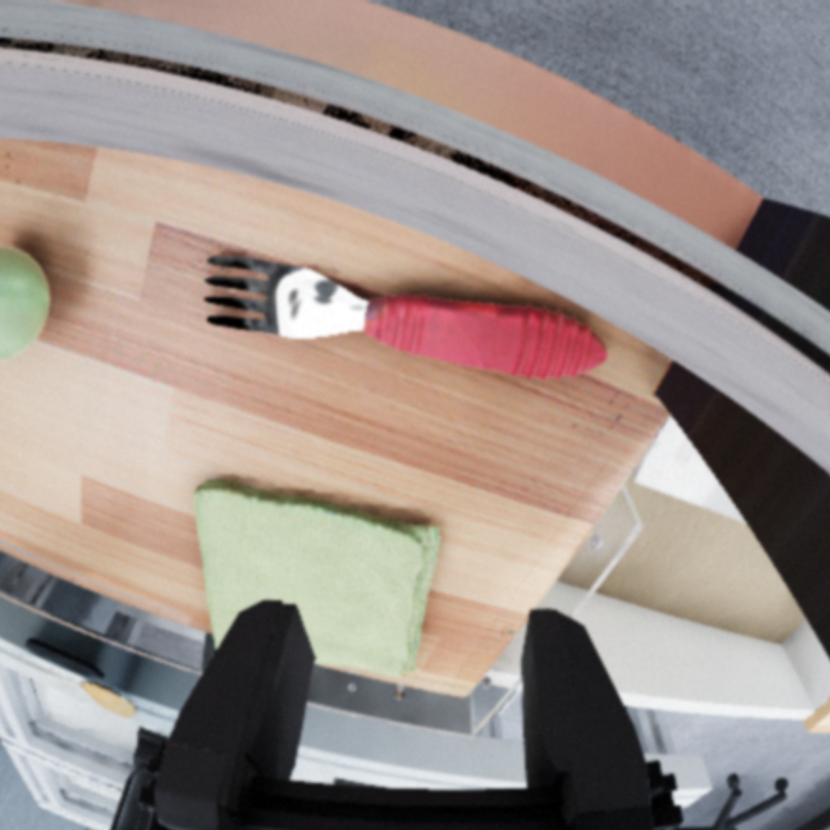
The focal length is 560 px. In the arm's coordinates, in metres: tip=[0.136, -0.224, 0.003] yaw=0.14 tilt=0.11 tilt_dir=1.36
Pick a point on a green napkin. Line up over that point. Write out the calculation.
Green napkin: pixel (358, 559)
Spot straight below the gripper: (419, 423)
Gap right in the image ≈ -0.027 m
Gap up in the image ≈ -0.058 m
Image right, in the arm's axes = (cos(yaw), sin(yaw)) = (cos(0.14), sin(0.14)) = (0.990, 0.140)
Image up, in the arm's axes = (-sin(yaw), cos(yaw)) = (-0.140, 0.990)
Move = gap right × image right + gap up × image up = -0.027 × (0.990, 0.140) + (-0.058) × (-0.140, 0.990) = (-0.019, -0.061) m
Target = tip + move = (0.136, -0.224) + (-0.019, -0.061) = (0.117, -0.285) m
Length of the move = √((-0.019)² + (-0.061)²) = 0.064 m
Already lined up (within 0.02 m)? 0.064 ≥ 0.02, so no
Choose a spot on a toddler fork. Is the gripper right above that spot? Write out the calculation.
Toddler fork: pixel (482, 347)
Spot straight below the gripper: (419, 423)
Gap right in the image ≈ 0.021 m
Gap up in the image ≈ 0.035 m
Image right, in the arm's axes = (cos(yaw), sin(yaw)) = (cos(0.14), sin(0.14)) = (0.990, 0.140)
Image up, in the arm's axes = (-sin(yaw), cos(yaw)) = (-0.140, 0.990)
Move = gap right × image right + gap up × image up = 0.021 × (0.990, 0.140) + 0.035 × (-0.140, 0.990) = (0.016, 0.038) m
Target = tip + move = (0.136, -0.224) + (0.016, 0.038) = (0.152, -0.186) m
Length of the move = √(0.016² + 0.038²) = 0.041 m
Lined up (within 0.02 m)? 0.041 ≥ 0.02, so no
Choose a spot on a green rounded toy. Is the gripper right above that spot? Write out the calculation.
Green rounded toy: pixel (0, 315)
Spot straight below the gripper: (419, 423)
Gap right in the image ≈ -0.135 m
Gap up in the image ≈ 0.065 m
Image right, in the arm's axes = (cos(yaw), sin(yaw)) = (cos(0.14), sin(0.14)) = (0.990, 0.140)
Image up, in the arm's axes = (-sin(yaw), cos(yaw)) = (-0.140, 0.990)
Move = gap right × image right + gap up × image up = -0.135 × (0.990, 0.140) + 0.065 × (-0.140, 0.990) = (-0.143, 0.045) m
Target = tip + move = (0.136, -0.224) + (-0.143, 0.045) = (-0.007, -0.179) m
Length of the move = √((-0.143)² + 0.045²) = 0.150 m
Lined up (within 0.02 m)? 0.150 ≥ 0.02, so no
